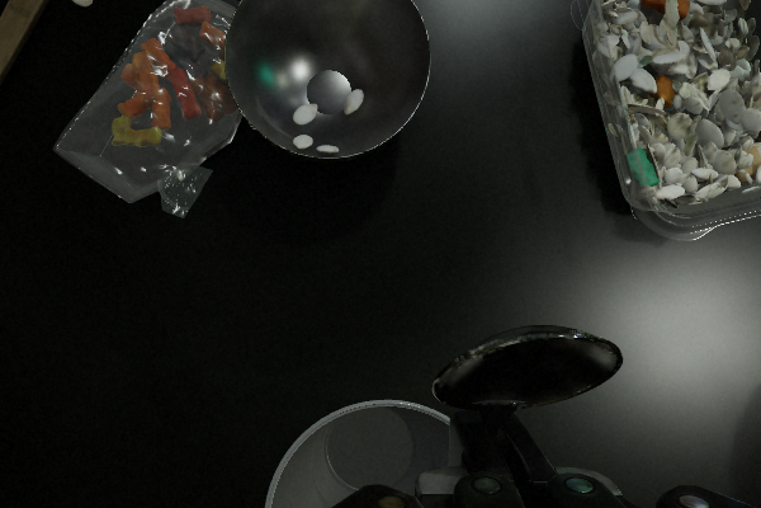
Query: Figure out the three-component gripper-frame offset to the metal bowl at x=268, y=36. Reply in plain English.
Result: To land the fingertips on the metal bowl at x=268, y=36, translate the gripper 81 millimeters left, 145 millimeters up and 294 millimeters forward.
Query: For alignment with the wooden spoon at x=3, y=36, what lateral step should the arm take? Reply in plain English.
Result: The horizontal offset in the image from the tool tip to the wooden spoon at x=3, y=36 is 256 millimeters left.
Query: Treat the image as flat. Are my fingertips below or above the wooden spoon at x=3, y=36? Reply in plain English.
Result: In the image, the fingertips are below the wooden spoon at x=3, y=36.
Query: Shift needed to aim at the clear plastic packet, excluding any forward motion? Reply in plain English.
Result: For a straight-on approach to the clear plastic packet, shift the end effector 144 millimeters left and 108 millimeters up.
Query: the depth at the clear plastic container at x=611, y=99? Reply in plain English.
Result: In camera coordinates, the clear plastic container has a depth of 387 millimeters.
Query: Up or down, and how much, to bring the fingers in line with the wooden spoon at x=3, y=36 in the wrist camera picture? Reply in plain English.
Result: To line the gripper up with the wooden spoon at x=3, y=36 in its own frame, it must move 147 millimeters up.
